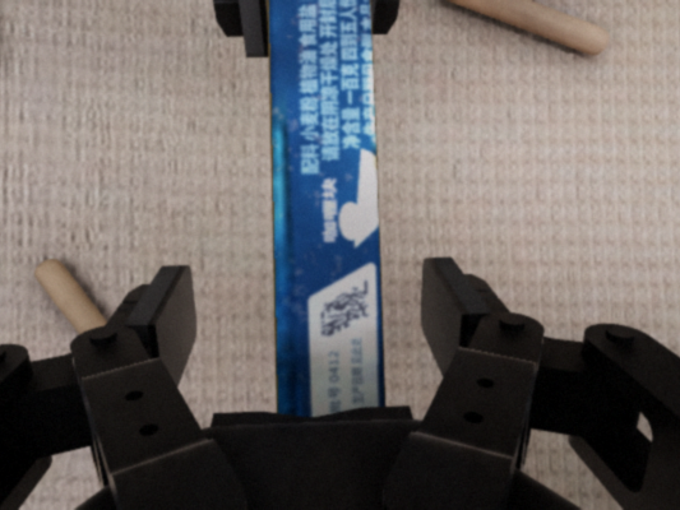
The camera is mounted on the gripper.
Q: What distance is there between point (584, 265) and the plain wooden drumstick at pixel (579, 41)? In centimetres, please. Roughly is fine.
A: Roughly 12 cm
Q: How far back from the lens is the plain wooden drumstick at pixel (579, 41)? In centimetres, please. Roughly is fine.
A: Roughly 32 cm
Q: How much more remote from the camera is point (576, 129) than point (234, 482)? In centimetres, please. Roughly is fine.
A: Roughly 27 cm
